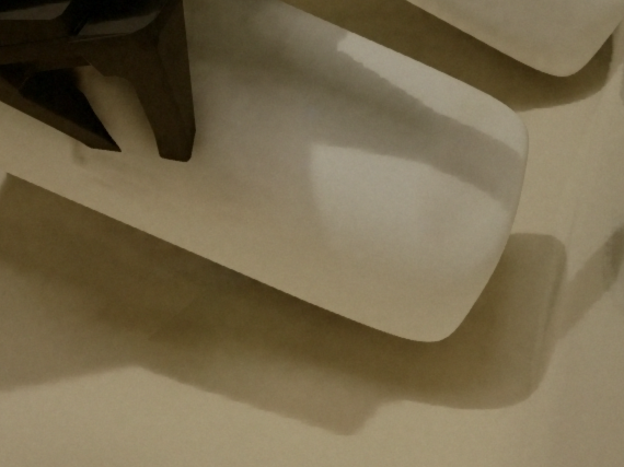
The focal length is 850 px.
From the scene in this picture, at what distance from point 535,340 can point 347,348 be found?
68mm

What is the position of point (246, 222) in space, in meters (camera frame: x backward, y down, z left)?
(-0.261, -0.003, 0.020)

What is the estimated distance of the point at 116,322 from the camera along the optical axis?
1.004 feet

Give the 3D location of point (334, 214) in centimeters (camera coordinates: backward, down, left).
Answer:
(-25.3, -0.5, -0.7)

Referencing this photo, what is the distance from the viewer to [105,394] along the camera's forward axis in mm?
277

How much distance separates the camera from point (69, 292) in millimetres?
315

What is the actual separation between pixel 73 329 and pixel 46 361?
1.8 centimetres

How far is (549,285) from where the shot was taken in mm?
324

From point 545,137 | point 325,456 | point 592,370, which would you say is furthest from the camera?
point 545,137

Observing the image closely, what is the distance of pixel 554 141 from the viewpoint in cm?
39.0

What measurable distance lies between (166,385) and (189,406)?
0.012 m

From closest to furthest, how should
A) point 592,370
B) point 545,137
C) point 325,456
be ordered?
1. point 592,370
2. point 325,456
3. point 545,137

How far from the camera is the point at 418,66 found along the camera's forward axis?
11.66 inches

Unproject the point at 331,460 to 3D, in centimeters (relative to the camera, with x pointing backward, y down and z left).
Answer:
(-26.9, 7.3, -0.6)

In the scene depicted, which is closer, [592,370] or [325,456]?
[592,370]

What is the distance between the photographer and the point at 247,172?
0.253 metres

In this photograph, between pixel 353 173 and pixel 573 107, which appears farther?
pixel 573 107

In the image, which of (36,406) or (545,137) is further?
(545,137)

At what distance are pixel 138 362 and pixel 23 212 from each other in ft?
0.297

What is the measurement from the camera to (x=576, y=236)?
32.9cm

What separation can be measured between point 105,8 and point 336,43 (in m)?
0.094

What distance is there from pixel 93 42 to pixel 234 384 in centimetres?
13.2

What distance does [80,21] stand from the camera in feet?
0.691
